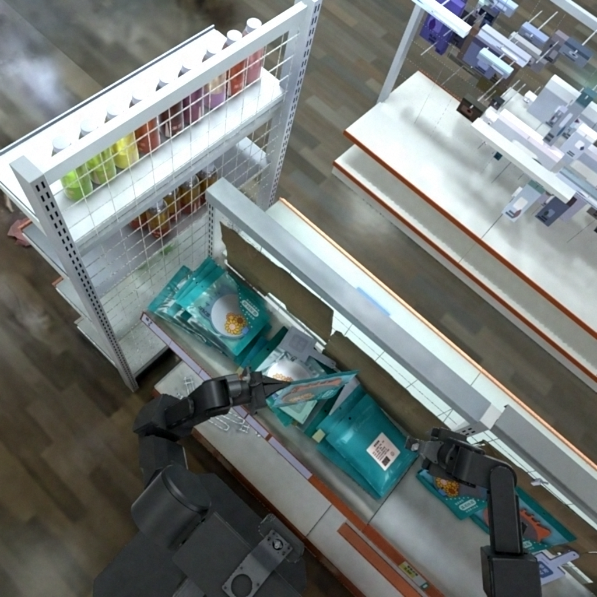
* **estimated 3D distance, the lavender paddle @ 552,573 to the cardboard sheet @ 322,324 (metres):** 0.92
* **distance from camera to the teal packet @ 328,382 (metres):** 1.29
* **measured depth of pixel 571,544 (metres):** 1.37
